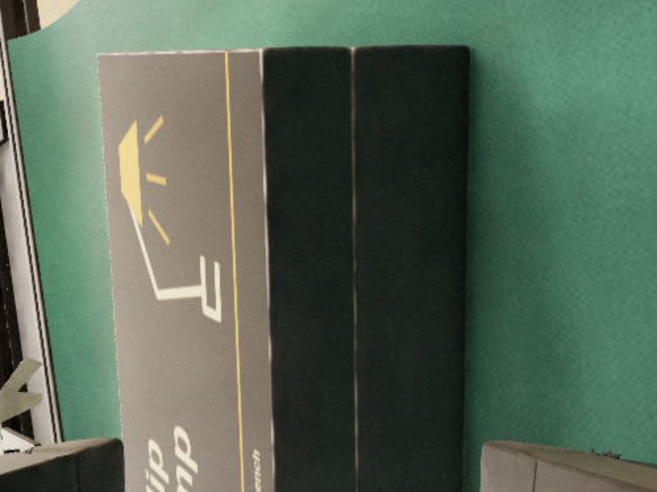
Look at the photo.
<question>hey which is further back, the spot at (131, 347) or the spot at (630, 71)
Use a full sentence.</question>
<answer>From the camera's viewpoint, the farther of the spot at (131, 347) and the spot at (630, 71) is the spot at (131, 347).</answer>
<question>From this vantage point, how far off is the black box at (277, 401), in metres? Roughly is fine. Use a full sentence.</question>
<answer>The z-distance from the camera to the black box at (277, 401) is 0.17 meters.</answer>
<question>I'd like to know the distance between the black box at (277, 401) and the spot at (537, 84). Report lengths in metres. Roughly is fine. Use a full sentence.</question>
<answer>distance from the black box at (277, 401) to the spot at (537, 84) is roughly 0.08 meters</answer>
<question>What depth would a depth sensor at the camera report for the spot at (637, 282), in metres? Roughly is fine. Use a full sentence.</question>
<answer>The distance between the lens and the spot at (637, 282) is 0.16 meters.</answer>
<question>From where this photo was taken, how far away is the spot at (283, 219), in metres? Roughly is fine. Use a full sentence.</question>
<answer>The distance between the lens and the spot at (283, 219) is 0.17 meters.</answer>
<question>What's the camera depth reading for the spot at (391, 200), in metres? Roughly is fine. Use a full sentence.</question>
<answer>Seen from the camera, the spot at (391, 200) lies at a depth of 0.18 meters.</answer>
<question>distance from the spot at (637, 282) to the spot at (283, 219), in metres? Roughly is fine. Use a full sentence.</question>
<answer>Measured in 3D, the distance from the spot at (637, 282) to the spot at (283, 219) is 0.07 meters.</answer>
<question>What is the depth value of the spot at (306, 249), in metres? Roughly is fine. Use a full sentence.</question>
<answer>The distance between the lens and the spot at (306, 249) is 0.17 meters.</answer>
